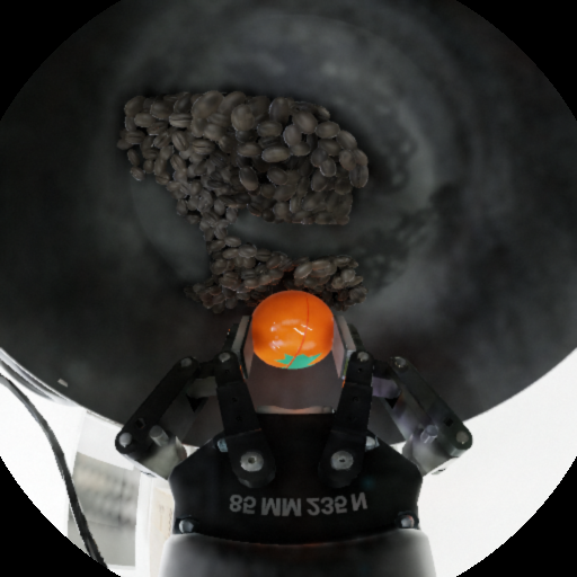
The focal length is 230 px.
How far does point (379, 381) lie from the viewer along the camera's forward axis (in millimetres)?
98

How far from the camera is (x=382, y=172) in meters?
0.100

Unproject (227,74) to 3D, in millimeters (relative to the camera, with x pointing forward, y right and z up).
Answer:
(66, -26, 92)

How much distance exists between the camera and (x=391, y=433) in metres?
0.117

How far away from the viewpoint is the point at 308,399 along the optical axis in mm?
153

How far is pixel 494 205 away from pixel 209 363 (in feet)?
0.582

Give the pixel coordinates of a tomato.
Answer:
[292, 328]

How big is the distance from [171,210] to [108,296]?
2.59 inches

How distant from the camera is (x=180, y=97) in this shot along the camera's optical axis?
0.219 ft

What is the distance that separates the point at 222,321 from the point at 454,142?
0.196 m

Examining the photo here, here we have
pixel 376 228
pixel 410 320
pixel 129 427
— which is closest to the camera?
pixel 129 427

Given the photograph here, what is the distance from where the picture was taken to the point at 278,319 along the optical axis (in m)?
0.127

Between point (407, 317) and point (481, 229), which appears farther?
point (407, 317)

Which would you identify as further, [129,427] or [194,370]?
[194,370]

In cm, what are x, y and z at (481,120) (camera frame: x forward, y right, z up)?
(6.2, 9.5, 8.2)

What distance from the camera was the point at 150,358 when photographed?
0.125m

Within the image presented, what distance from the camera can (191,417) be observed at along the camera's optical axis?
9.0 centimetres

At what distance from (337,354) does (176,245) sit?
0.119m
